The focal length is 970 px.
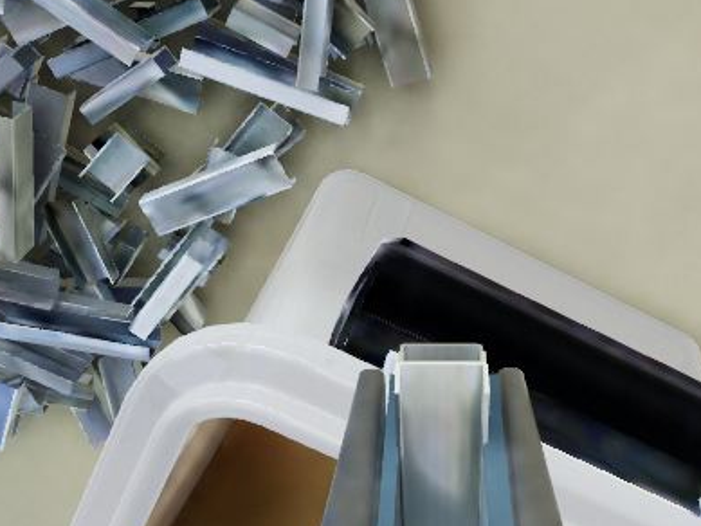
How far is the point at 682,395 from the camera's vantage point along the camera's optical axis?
0.22 metres

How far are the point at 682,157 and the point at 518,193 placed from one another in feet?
0.17

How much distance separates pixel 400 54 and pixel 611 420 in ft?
0.40

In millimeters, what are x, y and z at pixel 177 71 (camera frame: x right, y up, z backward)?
(-52, 58, -298)

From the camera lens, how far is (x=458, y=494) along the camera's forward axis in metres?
0.15

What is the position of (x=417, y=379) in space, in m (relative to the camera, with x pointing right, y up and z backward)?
(0.009, -0.016, -0.134)

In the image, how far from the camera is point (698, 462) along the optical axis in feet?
0.76

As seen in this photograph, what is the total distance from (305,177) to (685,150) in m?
0.12

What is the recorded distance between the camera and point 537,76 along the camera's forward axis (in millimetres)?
286

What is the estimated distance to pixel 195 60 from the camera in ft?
0.93

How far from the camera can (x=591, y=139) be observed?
0.960 ft

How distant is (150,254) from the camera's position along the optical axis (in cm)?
34.0

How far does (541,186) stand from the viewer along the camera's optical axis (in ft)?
0.99

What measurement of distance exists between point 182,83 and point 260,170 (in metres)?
0.04

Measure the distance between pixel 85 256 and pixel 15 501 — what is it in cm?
13.9

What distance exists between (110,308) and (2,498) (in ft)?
0.42

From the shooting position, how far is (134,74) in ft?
0.94

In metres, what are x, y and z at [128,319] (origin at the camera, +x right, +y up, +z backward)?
(-0.075, -0.019, -0.339)
